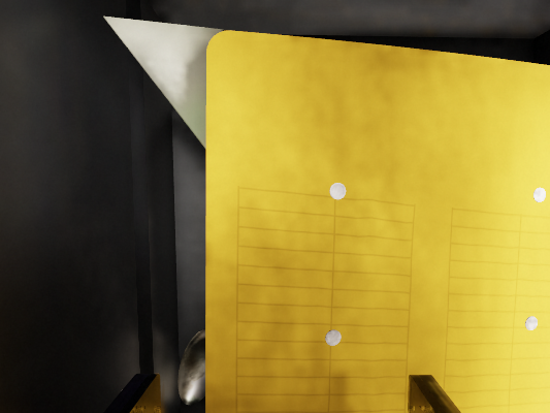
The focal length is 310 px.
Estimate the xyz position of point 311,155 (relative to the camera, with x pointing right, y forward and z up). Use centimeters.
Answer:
(1.8, 14.9, 2.5)

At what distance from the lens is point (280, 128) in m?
0.147

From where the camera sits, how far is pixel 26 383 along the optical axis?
11.0cm

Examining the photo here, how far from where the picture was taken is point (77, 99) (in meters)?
0.139

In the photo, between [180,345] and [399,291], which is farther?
[180,345]

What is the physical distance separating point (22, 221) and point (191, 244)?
0.151m

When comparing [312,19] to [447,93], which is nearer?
[447,93]

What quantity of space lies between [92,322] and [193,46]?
138 millimetres

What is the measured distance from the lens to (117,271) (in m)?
0.171

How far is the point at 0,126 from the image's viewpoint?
10.1cm

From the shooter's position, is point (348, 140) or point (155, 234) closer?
point (348, 140)

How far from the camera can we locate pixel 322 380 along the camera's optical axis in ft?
0.518

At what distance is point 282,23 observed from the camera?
0.229 m

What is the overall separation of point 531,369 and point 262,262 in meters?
0.176

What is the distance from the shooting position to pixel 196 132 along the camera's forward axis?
5.86 inches

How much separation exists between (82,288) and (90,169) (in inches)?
2.13

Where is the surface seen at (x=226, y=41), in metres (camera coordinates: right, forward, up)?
(-0.022, 0.143, 0.076)
